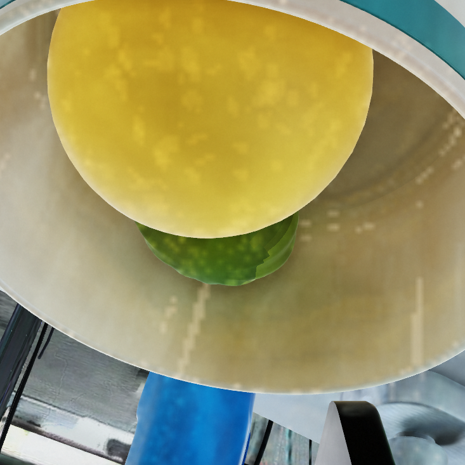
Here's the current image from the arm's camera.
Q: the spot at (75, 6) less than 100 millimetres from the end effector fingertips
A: yes
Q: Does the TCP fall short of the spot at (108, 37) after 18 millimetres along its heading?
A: yes
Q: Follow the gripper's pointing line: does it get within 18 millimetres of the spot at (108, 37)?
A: no
